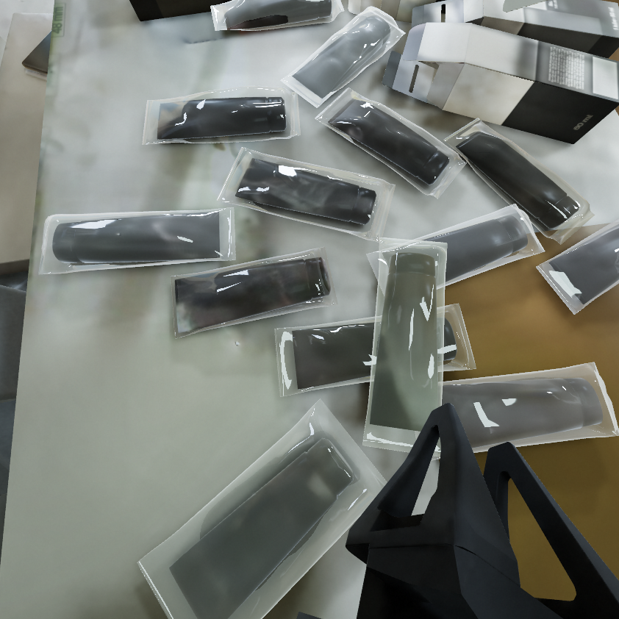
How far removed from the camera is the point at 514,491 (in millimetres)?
192

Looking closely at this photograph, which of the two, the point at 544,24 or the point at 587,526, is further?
the point at 544,24

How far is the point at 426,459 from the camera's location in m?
0.124

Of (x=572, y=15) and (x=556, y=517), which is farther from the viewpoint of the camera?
(x=572, y=15)

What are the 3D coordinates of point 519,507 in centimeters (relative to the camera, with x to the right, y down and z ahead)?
(17.5, 15.8, 18.9)

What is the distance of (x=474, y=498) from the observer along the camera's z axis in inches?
3.11

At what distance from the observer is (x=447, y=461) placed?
0.097 meters

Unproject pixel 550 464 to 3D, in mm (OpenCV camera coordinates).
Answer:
(209, 129, 193)

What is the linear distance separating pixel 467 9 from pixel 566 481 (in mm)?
506

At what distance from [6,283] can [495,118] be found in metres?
0.981

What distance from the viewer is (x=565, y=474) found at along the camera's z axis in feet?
0.627

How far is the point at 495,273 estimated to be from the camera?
230 mm

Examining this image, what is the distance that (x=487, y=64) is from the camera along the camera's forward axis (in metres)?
0.228

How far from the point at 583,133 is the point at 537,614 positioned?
0.428m

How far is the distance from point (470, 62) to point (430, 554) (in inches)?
15.26

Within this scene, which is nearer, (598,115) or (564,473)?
(564,473)

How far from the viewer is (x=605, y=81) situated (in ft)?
0.712
